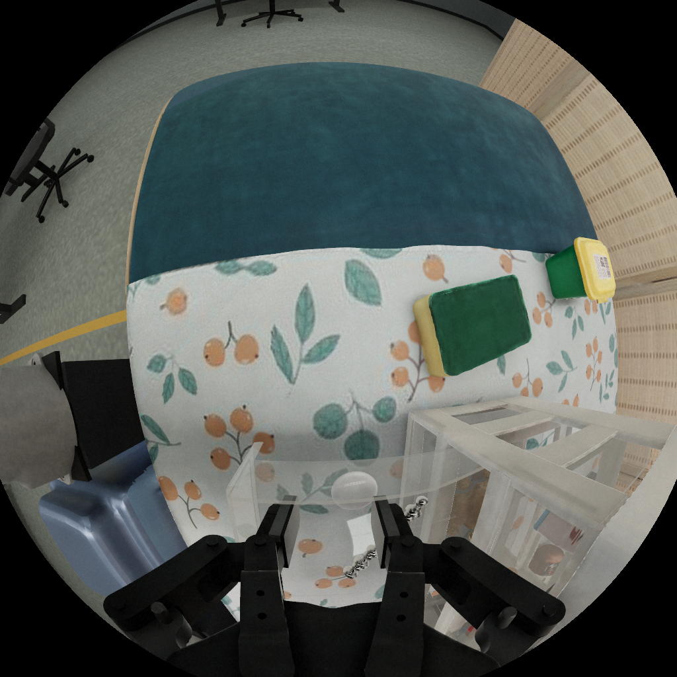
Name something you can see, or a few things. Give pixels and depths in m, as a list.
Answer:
- yellow lidded container (562, 278): 0.213 m

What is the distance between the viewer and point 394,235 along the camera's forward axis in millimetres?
221

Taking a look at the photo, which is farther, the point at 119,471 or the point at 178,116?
the point at 119,471

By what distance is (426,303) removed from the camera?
19.5 cm

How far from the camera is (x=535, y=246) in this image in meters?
0.242

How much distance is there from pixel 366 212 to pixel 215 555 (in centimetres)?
26.5

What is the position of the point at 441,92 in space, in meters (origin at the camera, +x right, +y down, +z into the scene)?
(0.166, -0.398, 0.244)

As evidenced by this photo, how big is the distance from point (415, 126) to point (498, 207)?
148mm

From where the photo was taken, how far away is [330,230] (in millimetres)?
215

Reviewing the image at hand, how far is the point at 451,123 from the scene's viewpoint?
23.9 cm

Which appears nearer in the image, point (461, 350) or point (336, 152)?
point (461, 350)

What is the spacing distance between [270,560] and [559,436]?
24.2 cm

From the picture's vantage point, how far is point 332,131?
0.221 metres

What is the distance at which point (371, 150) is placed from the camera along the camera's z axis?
22.4cm

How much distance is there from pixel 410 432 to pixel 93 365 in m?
0.413

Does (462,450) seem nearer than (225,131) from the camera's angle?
Yes

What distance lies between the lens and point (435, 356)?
0.199 m

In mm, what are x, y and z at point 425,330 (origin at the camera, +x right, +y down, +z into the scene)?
(74, -7, 205)
